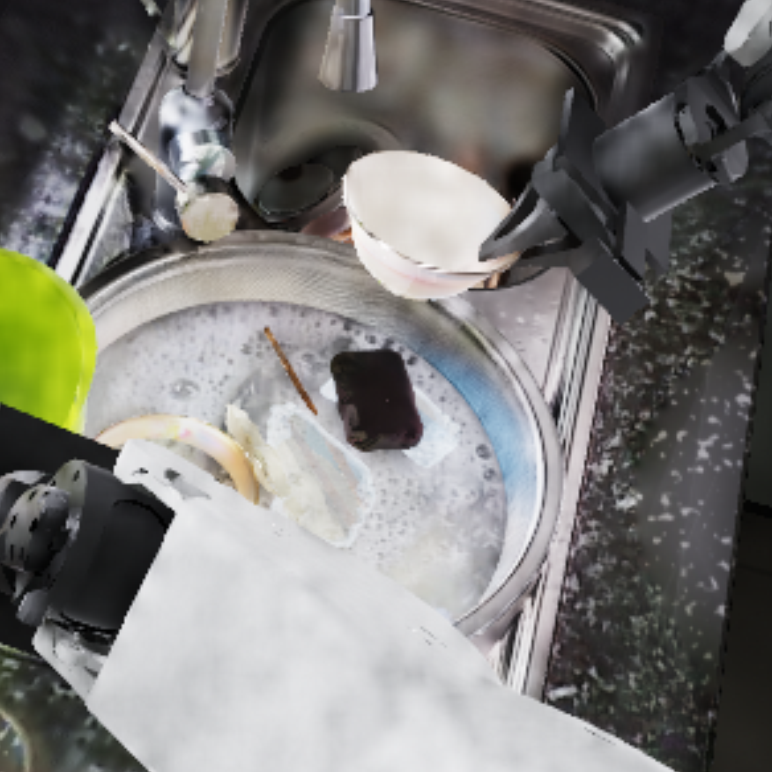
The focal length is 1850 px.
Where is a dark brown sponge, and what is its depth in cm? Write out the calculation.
Position in the image: (395, 413)
Endpoints: (335, 407), (414, 393)
Size in the image = sqrt((414 - 335)^2 + (407 - 393)^2) = 80 px
Actual size ≈ 5.4 cm
Distance from the camera = focal length * actual size / size in the image = 1850 * 5.4 / 80 = 124.9 cm
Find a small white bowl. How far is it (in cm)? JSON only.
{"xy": [411, 210], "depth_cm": 117.3}
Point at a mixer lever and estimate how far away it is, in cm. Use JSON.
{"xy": [199, 202], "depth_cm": 119.7}
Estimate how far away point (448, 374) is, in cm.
127.2
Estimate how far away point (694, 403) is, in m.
1.239
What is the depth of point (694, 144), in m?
1.019
